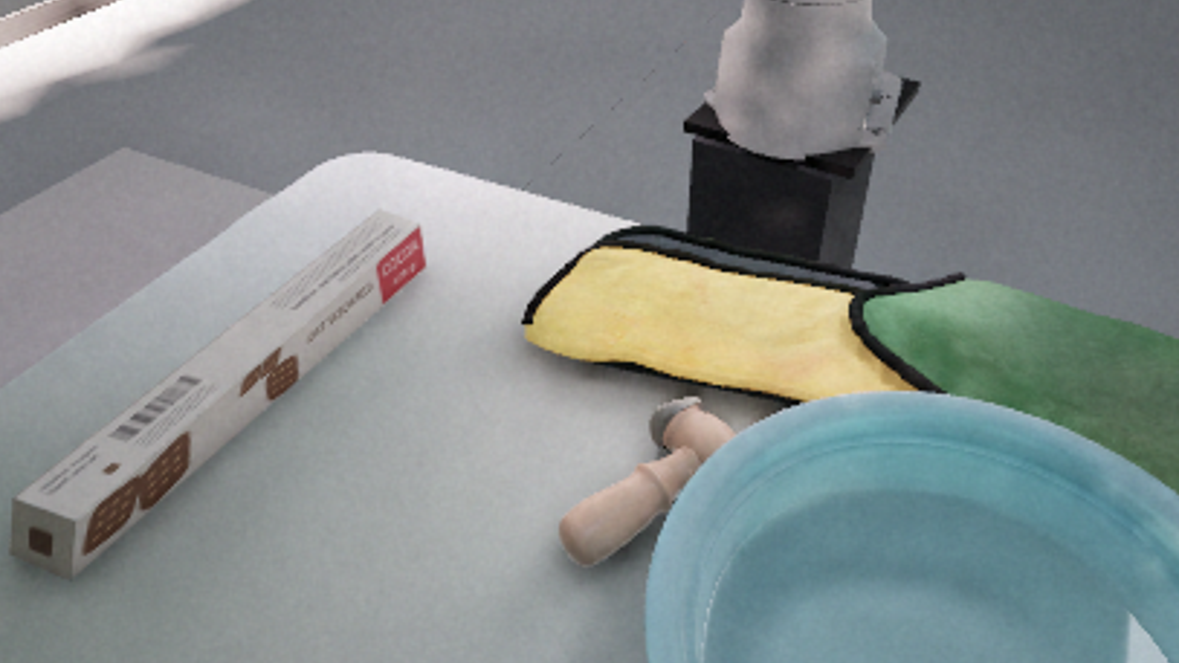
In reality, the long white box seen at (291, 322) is 2.1 inches wide.
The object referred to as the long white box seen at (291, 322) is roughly 12.3 inches long.
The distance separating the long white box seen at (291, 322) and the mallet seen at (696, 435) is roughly 10.6 inches.
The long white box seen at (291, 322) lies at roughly 23.1 inches from the camera.
